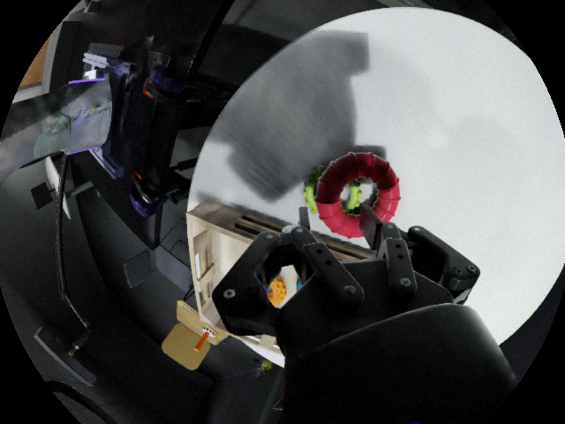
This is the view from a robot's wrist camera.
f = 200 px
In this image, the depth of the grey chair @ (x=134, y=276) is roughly 1.381 m.
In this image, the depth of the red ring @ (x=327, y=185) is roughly 0.184 m.
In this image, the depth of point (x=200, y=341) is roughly 1.148 m.
